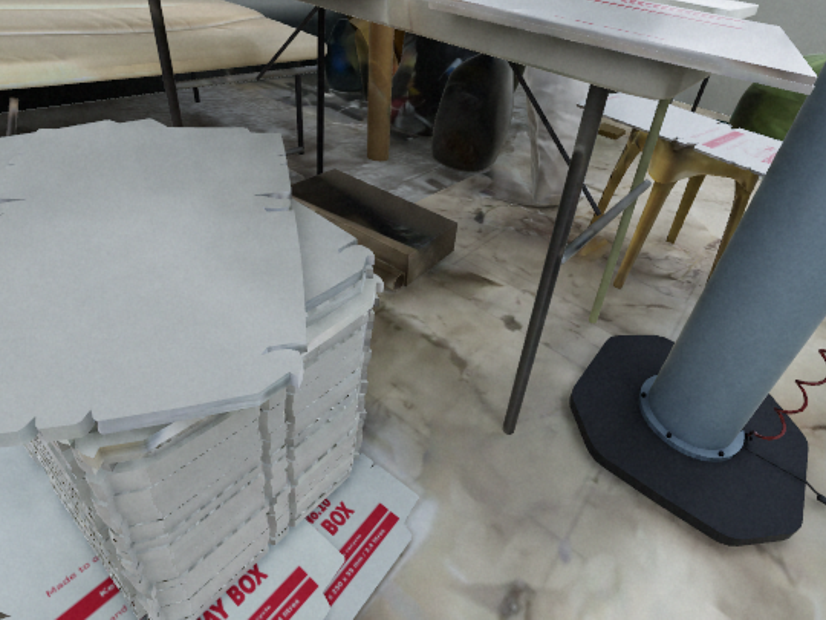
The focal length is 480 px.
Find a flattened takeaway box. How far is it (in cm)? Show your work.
Location: (347, 521)
Edge pixels: (310, 512), (388, 569)
Apparent size = √((388 − 310)² + (569 − 512)²) = 97 px
Physical size ≈ 15.5 cm
Distance = focal length × physical size ÷ apparent size = 480 × 15.5 ÷ 97 = 76.7 cm
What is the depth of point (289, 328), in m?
0.477
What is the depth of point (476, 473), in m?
0.870
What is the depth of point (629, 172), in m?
2.256
